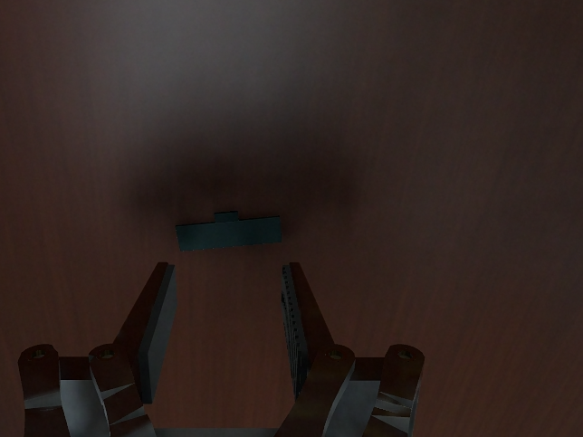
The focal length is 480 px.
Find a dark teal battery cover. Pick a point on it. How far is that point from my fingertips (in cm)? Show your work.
Where the fingertips would meet: at (228, 283), depth ≈ 20.9 cm
Dark teal battery cover: at (212, 234), depth ≈ 24.6 cm
Ahead = object depth − fingertip depth = 24.6 − 20.9 = 3.7 cm
Right of the fingertips ≈ -1.0 cm
Down from the fingertips ≈ -2.1 cm
Total distance = √(ahead² + right² + down²) = √(3.7² + (-1.0)² + (-2.1)²) = 4.4 cm
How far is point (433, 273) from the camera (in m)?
0.263
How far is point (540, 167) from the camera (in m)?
0.230
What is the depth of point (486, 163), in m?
0.229
